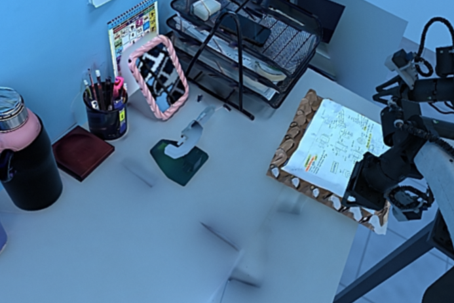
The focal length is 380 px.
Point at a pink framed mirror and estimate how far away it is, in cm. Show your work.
Pixel: (162, 75)
Edge pixels: (144, 44), (178, 107)
Size in pixels = √((178 − 144)² + (107 − 44)²) = 72 px
Real size ≈ 17.7 cm
Distance from the camera = focal length × real size ÷ size in pixels = 380 × 17.7 ÷ 72 = 93.4 cm
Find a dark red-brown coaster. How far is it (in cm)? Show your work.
Pixel: (80, 159)
Edge pixels: (60, 169), (96, 135)
Size in pixels = √((96 − 60)² + (169 − 135)²) = 50 px
Real size ≈ 10.3 cm
Distance from the camera = focal length × real size ÷ size in pixels = 380 × 10.3 ÷ 50 = 78.3 cm
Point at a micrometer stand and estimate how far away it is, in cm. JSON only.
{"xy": [175, 153], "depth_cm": 78.0}
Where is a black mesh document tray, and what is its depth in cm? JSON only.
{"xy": [274, 54], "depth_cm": 93.5}
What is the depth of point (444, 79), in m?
0.863
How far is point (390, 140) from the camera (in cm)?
65.1
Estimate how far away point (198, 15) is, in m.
0.933
